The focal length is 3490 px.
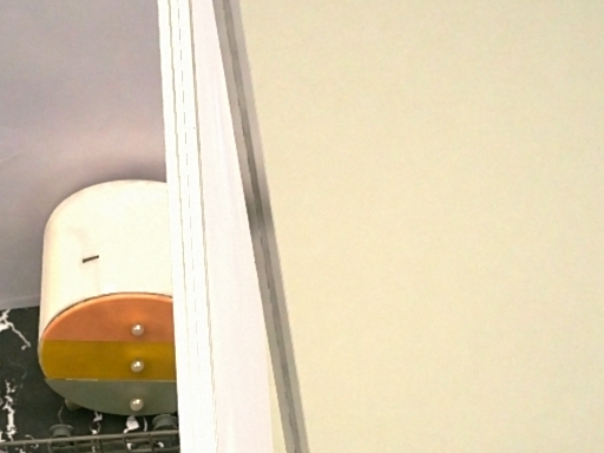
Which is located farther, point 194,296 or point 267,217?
point 267,217

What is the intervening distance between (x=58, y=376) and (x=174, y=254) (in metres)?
0.998

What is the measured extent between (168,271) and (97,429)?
27.2cm

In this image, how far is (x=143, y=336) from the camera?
4015 mm

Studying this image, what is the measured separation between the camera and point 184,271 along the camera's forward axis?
3112 millimetres

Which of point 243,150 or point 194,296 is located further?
point 243,150

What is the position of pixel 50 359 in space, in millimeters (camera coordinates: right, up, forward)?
(-293, -154, 4058)

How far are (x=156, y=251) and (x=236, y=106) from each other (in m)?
0.190

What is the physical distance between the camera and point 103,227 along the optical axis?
403.0cm

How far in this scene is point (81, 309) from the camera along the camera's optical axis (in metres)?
3.978

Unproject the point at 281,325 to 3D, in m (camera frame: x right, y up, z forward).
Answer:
(-0.026, -0.123, 4.363)

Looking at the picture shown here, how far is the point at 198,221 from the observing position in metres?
3.134

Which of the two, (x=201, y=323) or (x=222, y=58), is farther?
(x=222, y=58)

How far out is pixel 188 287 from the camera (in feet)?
10.179

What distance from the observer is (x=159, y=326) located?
3998 mm

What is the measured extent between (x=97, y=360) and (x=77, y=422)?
0.450 ft

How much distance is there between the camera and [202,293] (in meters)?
3.086
